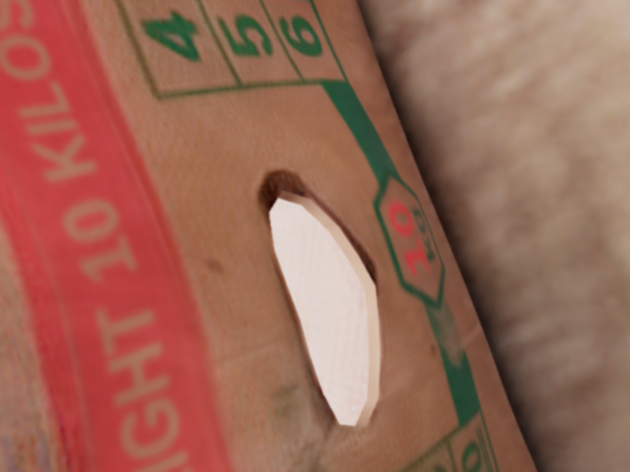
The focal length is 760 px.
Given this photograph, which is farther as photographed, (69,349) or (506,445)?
(506,445)

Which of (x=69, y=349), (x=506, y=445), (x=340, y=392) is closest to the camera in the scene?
(x=69, y=349)

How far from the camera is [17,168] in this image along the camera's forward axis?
0.177 m

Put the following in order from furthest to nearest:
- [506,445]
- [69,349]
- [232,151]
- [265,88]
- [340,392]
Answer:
[340,392]
[506,445]
[265,88]
[232,151]
[69,349]

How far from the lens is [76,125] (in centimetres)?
19.0

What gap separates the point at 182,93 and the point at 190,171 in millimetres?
25

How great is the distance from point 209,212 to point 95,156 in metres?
0.033

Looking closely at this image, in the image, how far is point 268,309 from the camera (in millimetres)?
204

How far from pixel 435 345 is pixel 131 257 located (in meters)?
0.112

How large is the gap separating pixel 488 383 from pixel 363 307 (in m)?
0.060

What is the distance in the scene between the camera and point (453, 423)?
25.1 centimetres

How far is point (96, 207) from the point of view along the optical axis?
18.5 centimetres

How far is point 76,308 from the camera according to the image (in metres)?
0.175

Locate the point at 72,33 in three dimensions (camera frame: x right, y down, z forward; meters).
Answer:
(-0.065, -0.054, 0.198)

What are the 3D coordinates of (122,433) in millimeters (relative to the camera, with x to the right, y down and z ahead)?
(-46, 47, 180)

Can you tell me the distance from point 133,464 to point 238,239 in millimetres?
63

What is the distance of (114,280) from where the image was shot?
0.182 meters

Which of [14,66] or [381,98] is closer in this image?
[14,66]

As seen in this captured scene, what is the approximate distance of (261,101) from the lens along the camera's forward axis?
23.2 centimetres

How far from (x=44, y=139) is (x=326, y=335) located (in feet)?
0.590

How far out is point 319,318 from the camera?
1.099 ft

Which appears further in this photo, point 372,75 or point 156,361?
point 372,75

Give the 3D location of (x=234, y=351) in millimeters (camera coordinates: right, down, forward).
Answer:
(-21, 30, 197)
